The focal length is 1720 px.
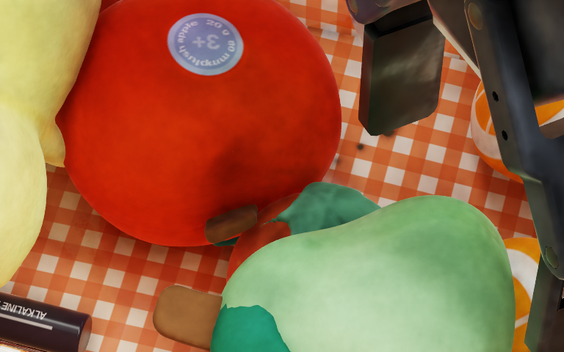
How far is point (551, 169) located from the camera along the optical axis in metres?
0.370

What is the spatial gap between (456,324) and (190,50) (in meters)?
0.113

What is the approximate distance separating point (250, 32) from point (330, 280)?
8.6 centimetres

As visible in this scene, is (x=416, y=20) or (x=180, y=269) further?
(x=180, y=269)

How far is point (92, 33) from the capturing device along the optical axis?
48.9cm

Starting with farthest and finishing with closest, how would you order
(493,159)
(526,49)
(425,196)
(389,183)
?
(389,183)
(493,159)
(425,196)
(526,49)

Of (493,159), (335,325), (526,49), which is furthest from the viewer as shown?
(493,159)

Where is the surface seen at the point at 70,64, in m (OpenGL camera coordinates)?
(-0.059, 0.031, -0.477)

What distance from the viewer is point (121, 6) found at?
0.498 metres

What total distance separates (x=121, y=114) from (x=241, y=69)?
0.035 m

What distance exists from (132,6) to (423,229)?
0.115m

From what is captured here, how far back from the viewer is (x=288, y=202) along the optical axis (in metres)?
0.493

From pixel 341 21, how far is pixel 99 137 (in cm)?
11.1

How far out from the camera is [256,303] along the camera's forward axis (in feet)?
1.456

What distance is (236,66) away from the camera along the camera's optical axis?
1.564ft

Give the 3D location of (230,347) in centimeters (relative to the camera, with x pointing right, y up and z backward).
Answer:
(-1.3, -4.4, -44.1)

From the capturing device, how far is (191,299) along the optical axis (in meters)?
0.454

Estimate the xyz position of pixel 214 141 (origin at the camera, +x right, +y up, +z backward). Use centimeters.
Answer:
(-1.9, 0.9, -47.2)

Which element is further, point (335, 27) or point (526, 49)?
point (335, 27)

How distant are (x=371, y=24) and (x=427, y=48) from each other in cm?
1.9

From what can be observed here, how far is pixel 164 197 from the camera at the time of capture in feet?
1.576

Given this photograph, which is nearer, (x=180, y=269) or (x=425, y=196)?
(x=425, y=196)

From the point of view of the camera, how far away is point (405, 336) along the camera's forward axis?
1.395ft
